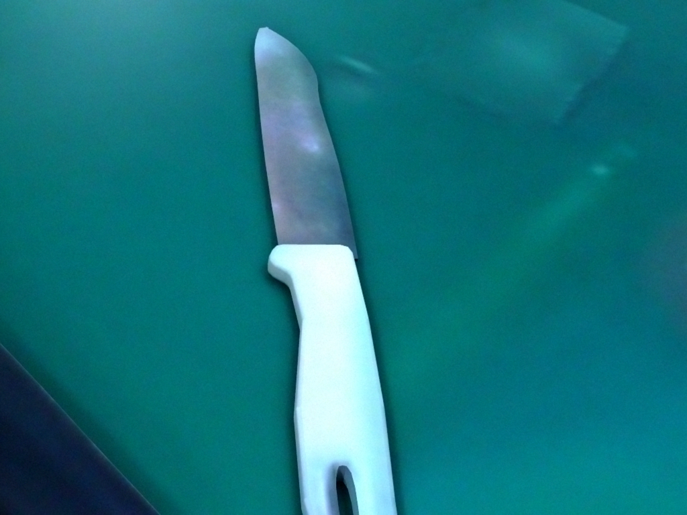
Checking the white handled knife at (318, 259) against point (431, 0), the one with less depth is the white handled knife at (318, 259).
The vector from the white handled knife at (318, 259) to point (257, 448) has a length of 0.055 m.
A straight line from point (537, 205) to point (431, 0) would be 0.086 m long.
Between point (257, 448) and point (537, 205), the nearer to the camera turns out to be point (257, 448).
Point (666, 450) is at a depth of 0.400 m.
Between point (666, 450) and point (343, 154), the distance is 0.116 m.
